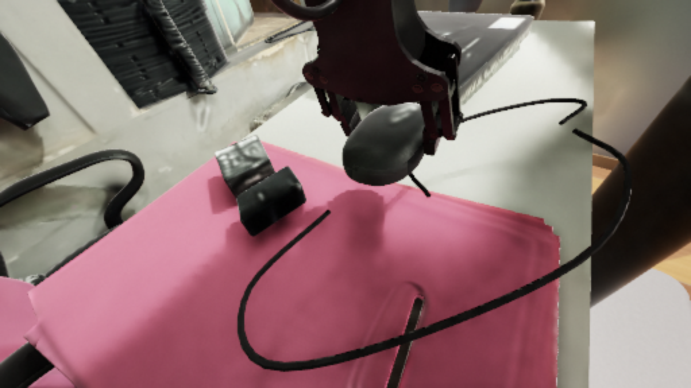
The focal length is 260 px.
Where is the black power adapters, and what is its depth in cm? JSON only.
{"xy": [278, 191], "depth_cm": 23.8}
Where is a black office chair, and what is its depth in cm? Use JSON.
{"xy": [54, 174], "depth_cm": 62.2}
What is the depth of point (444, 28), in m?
0.48
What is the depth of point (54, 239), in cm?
72.9
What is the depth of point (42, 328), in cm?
21.0
